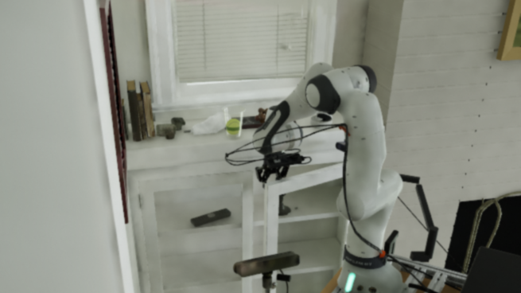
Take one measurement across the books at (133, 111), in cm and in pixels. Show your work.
True size ~ 25.1 cm
Edges: (130, 80), (137, 141)
Size in pixels = sqrt((137 - 130)**2 + (141 - 80)**2) = 61 px
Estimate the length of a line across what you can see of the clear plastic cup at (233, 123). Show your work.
True size ~ 13.5 cm
Edges: (233, 105), (233, 137)
Size in pixels = 137 - 105 = 32 px
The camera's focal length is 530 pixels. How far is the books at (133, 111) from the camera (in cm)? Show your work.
Depth = focal length * true size / size in pixels = 530 * 25.1 / 61 = 218.1 cm
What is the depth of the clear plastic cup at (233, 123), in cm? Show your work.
Depth = focal length * true size / size in pixels = 530 * 13.5 / 32 = 223.6 cm
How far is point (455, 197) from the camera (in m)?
2.421
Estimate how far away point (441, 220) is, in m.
2.475
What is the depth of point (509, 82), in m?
2.178
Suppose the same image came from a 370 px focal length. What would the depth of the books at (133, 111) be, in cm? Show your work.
Depth = focal length * true size / size in pixels = 370 * 25.1 / 61 = 152.2 cm
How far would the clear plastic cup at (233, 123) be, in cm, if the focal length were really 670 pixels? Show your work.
Depth = focal length * true size / size in pixels = 670 * 13.5 / 32 = 282.7 cm
